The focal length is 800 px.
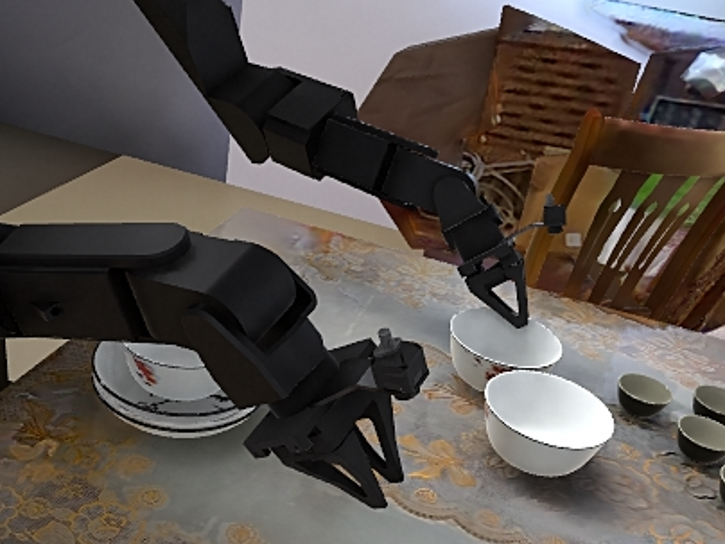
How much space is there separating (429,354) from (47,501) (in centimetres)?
50.6

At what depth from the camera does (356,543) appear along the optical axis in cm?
69.2

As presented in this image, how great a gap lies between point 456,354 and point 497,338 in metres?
0.10

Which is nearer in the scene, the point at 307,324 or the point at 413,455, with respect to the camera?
the point at 307,324

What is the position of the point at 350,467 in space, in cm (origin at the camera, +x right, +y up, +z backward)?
(-0.8, -13.1, -52.3)

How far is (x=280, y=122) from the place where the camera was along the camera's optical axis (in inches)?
41.72

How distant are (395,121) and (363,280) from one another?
42.72 inches

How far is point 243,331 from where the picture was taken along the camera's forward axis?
49.5 cm

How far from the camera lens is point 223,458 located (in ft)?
2.49

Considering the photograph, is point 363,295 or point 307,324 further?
point 363,295

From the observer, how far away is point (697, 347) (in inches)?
45.29

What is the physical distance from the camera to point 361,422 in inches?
33.57

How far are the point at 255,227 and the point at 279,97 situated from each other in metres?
0.24

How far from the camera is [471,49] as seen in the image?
7.252 feet

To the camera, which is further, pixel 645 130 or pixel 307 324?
pixel 645 130

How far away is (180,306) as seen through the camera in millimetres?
514

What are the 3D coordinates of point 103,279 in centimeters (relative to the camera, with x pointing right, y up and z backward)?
(-17.6, -0.5, -52.8)
